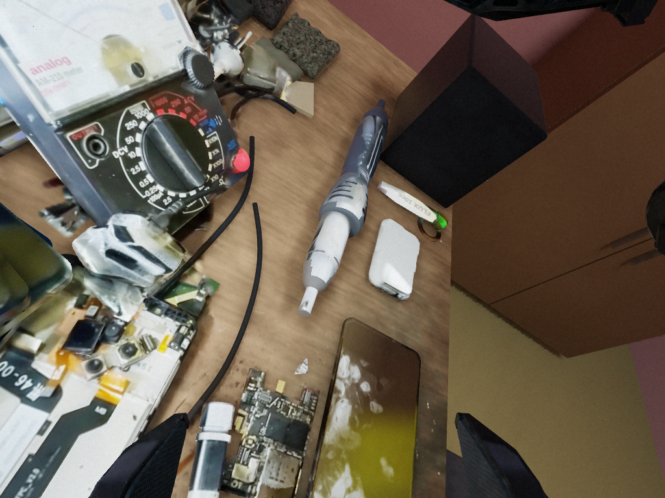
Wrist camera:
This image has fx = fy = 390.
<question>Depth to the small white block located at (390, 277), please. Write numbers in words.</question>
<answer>Three hundred nine millimetres</answer>
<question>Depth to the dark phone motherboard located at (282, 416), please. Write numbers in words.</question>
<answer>Two hundred twenty millimetres</answer>
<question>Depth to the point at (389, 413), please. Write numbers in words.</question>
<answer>Two hundred fifty-eight millimetres</answer>
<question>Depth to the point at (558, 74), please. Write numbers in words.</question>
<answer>One thousand one hundred two millimetres</answer>
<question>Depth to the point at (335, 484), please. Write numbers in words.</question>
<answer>Two hundred eighteen millimetres</answer>
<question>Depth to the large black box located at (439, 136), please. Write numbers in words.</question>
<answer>Three hundred fifty-one millimetres</answer>
